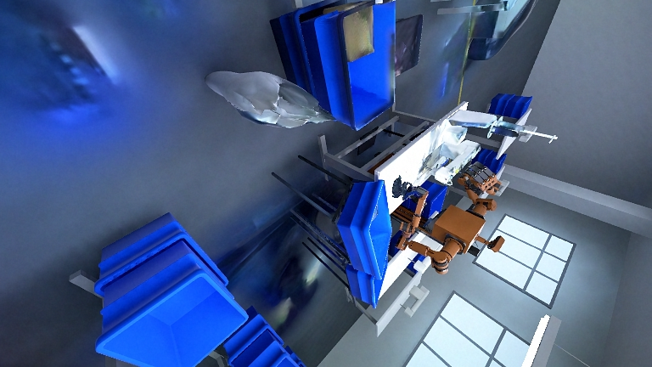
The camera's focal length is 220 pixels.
**Question:** Checking: how far is the surface at (217, 330) from my camera right now?
a) 2 feet
b) 4 feet
**Answer:** b) 4 feet

**Question:** Checking: how far is the white sewing machine at (460, 159) from my camera right now?
a) 2 feet
b) 3 feet
c) 6 feet
d) 1 foot
**Answer:** c) 6 feet

**Question:** Checking: how far is the blue bin at (359, 211) from my camera right now?
a) 9 feet
b) 20 feet
c) 4 feet
d) 42 feet
**Answer:** c) 4 feet

**Question:** Checking: how far is the surface at (369, 290) from my camera right now?
a) 5 feet
b) 9 feet
c) 15 feet
**Answer:** a) 5 feet

**Question:** Checking: how far is the surface at (447, 122) from my camera right now?
a) 9 feet
b) 6 feet
c) 14 feet
**Answer:** b) 6 feet

**Question:** Checking: how far is the surface at (368, 256) from my camera right now?
a) 1 foot
b) 4 feet
c) 2 feet
d) 3 feet
**Answer:** b) 4 feet

**Question:** Check which of the surface at (164, 239) and the surface at (201, 258) is farther from the camera.
a) the surface at (164, 239)
b) the surface at (201, 258)
**Answer:** b) the surface at (201, 258)

